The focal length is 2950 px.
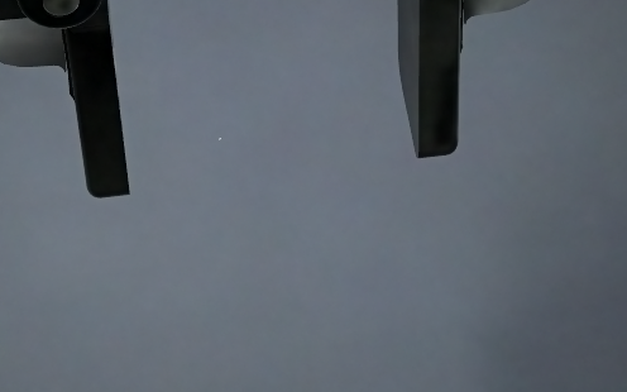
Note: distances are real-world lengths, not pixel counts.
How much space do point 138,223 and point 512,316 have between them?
0.074m

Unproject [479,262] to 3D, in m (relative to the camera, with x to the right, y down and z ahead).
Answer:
(0.031, 0.012, 0.555)

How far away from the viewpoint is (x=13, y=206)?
1.860 ft

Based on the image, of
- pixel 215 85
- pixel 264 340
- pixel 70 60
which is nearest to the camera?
pixel 70 60

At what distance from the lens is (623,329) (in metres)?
0.543

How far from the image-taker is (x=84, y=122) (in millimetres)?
431

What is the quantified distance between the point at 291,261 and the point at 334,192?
19 millimetres

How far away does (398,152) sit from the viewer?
1.886ft

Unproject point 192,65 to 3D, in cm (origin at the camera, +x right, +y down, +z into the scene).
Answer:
(-2.4, -2.6, 59.3)

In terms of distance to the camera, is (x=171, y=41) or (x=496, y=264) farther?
(x=171, y=41)

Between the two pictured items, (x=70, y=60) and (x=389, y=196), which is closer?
(x=70, y=60)

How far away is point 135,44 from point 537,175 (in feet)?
0.289

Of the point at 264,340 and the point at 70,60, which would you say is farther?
the point at 264,340

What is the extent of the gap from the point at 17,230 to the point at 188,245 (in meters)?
0.033

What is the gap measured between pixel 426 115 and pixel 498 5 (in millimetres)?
21

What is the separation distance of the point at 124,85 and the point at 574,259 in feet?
0.326

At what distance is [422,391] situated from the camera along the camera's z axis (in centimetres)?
53.4

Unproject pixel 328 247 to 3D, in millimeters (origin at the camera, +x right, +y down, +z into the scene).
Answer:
(3, 10, 558)

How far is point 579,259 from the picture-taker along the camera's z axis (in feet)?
1.820

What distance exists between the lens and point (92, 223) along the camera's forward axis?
22.18 inches

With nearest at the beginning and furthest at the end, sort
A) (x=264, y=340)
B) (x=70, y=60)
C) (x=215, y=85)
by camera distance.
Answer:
(x=70, y=60), (x=264, y=340), (x=215, y=85)

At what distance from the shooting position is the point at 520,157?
0.573 metres

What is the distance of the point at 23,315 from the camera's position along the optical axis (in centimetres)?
54.8
